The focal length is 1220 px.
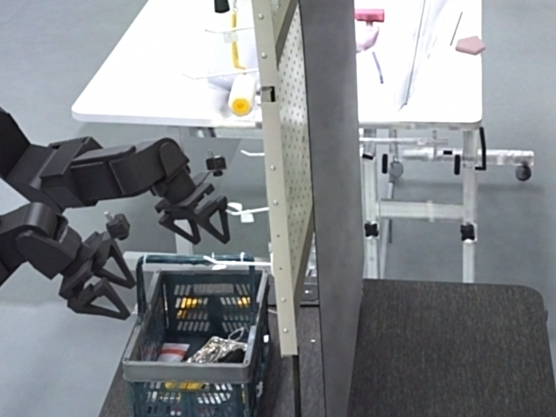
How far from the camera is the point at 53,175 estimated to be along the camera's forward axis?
2085mm

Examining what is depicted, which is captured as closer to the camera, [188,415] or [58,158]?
[188,415]

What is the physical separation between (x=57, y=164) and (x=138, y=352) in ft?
1.194

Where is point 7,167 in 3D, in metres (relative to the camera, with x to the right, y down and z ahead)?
(-0.478, -0.072, 2.162)

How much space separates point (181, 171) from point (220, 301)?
279 mm

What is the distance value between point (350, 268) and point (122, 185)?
0.397 meters

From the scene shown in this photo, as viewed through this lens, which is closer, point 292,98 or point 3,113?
point 292,98

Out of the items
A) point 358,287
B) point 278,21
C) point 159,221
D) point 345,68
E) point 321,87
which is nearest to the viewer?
point 321,87

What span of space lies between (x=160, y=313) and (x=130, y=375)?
0.878 ft

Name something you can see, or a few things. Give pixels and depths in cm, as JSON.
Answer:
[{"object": "teal basket", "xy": [259, 319], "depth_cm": 202.3}, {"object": "paint roller", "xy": [238, 107], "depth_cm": 189.1}]

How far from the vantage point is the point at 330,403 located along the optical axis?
5.671 ft

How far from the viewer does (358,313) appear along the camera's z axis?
7.367 ft

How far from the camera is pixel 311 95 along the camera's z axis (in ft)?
4.834

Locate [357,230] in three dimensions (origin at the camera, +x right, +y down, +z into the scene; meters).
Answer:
(0.146, 0.041, 2.234)

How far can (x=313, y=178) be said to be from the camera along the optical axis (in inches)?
59.31

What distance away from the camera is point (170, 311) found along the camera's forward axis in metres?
2.200

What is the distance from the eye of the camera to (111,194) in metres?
2.020

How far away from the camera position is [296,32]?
1.898 m
